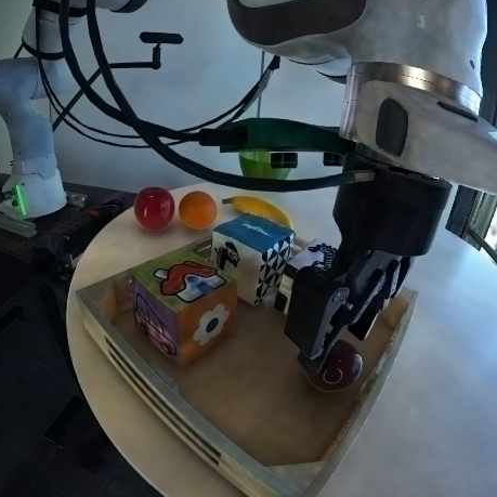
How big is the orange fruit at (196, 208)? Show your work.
Physical size ~ 7.1 cm
Edge pixels: (184, 196), (212, 224)
Apparent size = sqrt((212 - 184)**2 + (224 - 196)**2) = 40 px
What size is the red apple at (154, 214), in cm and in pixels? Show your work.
Physical size ~ 7.8 cm
Edge pixels: (154, 187), (154, 230)
Apparent size = 230 - 187 = 43 px
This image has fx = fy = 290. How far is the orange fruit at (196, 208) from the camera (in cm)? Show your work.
Depth = focal length * physical size / apparent size = 290 * 7.1 / 40 = 51.5 cm
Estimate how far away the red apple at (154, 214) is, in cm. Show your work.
Depth = focal length * physical size / apparent size = 290 * 7.8 / 43 = 52.6 cm
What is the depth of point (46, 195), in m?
0.615
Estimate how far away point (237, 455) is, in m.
0.147
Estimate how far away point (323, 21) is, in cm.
12.1
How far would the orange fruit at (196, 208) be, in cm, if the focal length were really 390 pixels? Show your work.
Depth = focal length * physical size / apparent size = 390 * 7.1 / 40 = 69.2 cm
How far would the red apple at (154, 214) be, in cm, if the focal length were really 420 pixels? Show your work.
Depth = focal length * physical size / apparent size = 420 * 7.8 / 43 = 76.2 cm
